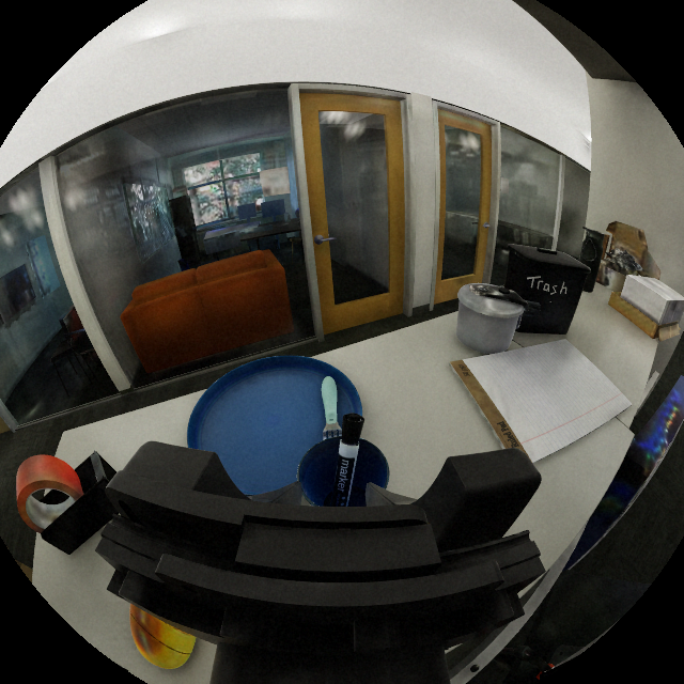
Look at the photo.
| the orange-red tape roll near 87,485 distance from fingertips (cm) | 36 |
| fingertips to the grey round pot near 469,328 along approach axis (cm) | 31 |
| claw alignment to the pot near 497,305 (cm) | 27 right and 5 up |
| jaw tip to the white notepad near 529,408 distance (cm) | 33 |
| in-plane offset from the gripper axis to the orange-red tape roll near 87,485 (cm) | 34 left and 12 down |
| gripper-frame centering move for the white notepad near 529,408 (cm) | 28 right and 7 down |
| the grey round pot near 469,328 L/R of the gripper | right |
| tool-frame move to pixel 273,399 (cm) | 9 left, 8 down and 23 forward |
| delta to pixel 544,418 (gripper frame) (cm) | 29 right, 8 down and 13 forward |
